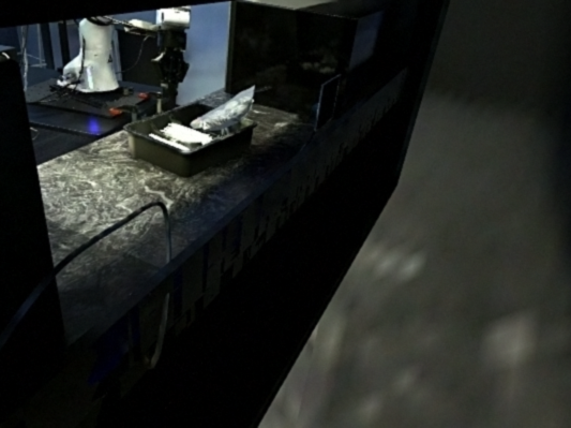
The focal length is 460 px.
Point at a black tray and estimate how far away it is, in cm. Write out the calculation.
Position in the image: (242, 137)
Opposite edges: (136, 157), (253, 121)
Apparent span = sqrt((253 - 136)^2 + (157 - 121)^2) = 122 px
Actual span: about 34.8 cm
Distance = focal length * actual span / apparent span = 460 * 34.8 / 122 = 131.2 cm
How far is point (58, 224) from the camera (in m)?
0.935
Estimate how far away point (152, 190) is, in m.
1.088
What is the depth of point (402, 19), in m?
1.939
